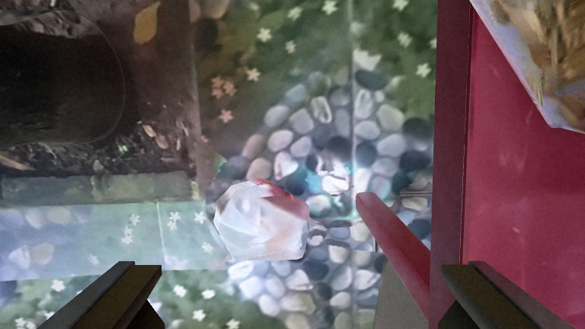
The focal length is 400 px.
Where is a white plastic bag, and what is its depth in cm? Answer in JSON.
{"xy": [247, 231], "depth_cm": 63.1}
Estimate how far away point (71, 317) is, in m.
0.081
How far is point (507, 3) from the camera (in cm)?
18.7
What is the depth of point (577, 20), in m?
0.174
